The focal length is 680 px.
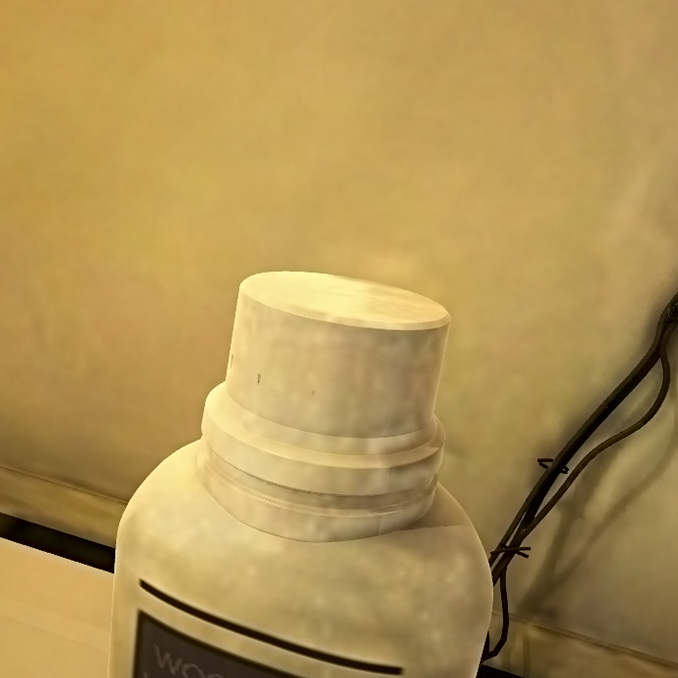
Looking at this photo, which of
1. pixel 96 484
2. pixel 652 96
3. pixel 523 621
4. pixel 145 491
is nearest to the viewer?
pixel 145 491

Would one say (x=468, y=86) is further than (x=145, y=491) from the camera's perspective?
Yes

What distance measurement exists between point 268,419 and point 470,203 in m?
0.273

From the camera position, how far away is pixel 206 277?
0.466 m

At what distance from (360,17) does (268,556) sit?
33.6cm

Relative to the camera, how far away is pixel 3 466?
0.541m

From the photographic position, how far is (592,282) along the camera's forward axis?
0.404 meters

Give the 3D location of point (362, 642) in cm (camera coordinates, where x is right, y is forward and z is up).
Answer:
(0.6, 18.0, -8.1)

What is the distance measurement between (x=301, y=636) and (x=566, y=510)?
303 millimetres

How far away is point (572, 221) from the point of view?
39.9 cm

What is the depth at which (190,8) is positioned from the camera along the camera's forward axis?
16.84 inches

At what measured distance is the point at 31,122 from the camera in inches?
18.61

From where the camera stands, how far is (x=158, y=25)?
0.435 m

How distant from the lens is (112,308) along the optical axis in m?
0.489

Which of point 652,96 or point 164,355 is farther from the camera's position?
point 164,355

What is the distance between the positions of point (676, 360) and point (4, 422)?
48.8 centimetres

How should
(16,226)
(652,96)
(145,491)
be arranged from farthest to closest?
(16,226) > (652,96) > (145,491)

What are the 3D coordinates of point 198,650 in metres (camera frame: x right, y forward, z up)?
(-0.040, 0.194, -0.090)

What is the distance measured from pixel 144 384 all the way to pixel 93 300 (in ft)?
0.231

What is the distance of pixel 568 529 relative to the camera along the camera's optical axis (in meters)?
0.441

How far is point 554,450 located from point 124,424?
30.9 centimetres

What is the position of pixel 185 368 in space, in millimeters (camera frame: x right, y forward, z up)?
(-110, 486, -21)

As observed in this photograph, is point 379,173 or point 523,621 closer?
point 379,173
